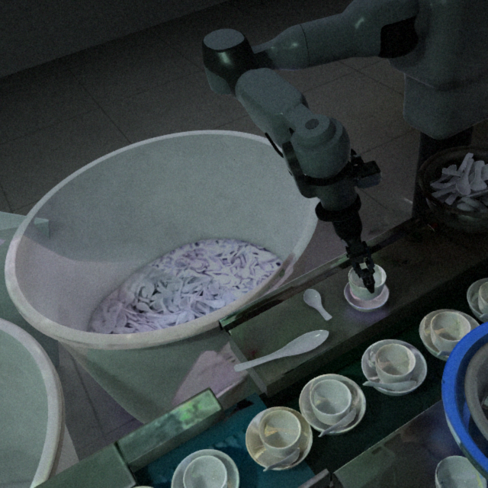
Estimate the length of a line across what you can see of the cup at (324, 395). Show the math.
Physical span: about 7.2 cm
Edges: (314, 385), (345, 415)
Span in the image = sqrt((345 - 314)^2 + (415 - 385)^2) = 43 px
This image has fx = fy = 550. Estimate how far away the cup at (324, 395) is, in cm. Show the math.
Depth = focal length * physical span / span in the image = 550 * 7.2 / 43 = 92.1 cm
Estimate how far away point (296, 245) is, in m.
1.525
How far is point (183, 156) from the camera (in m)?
2.060
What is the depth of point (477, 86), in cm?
127.3
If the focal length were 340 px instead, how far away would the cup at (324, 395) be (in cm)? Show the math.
Depth = focal length * physical span / span in the image = 340 * 7.2 / 43 = 56.9 cm
